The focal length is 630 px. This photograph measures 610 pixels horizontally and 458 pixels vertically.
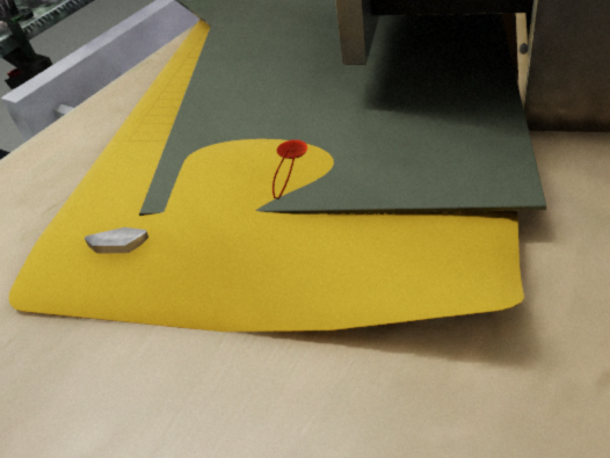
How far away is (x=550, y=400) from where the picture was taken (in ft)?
0.789

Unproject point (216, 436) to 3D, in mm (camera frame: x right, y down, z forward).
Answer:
(-35, 82, 250)

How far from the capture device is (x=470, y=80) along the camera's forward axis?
1.250 ft

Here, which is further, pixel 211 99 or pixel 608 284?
pixel 211 99

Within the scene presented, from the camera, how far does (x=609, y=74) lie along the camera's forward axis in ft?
1.080

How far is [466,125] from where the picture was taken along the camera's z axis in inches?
13.63

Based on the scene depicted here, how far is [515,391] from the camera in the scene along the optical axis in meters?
0.246

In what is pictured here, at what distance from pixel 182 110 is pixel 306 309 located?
17.8 cm

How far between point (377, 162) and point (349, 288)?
83 millimetres

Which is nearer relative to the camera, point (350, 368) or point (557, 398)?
point (557, 398)

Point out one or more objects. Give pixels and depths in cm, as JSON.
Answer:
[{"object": "yellow envelope", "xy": [300, 275], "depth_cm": 28.8}, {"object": "grey-green folder", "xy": [269, 48], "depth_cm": 44.6}]

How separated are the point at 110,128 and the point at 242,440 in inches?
10.04

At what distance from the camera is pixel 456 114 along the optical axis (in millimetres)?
356

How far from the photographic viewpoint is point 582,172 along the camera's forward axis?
1.095 feet

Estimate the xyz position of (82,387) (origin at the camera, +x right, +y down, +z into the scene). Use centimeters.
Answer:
(-9.6, 6.9, 27.6)

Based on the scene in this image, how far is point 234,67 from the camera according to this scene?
431 millimetres

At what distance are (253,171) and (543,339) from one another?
166 mm

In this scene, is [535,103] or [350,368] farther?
[535,103]
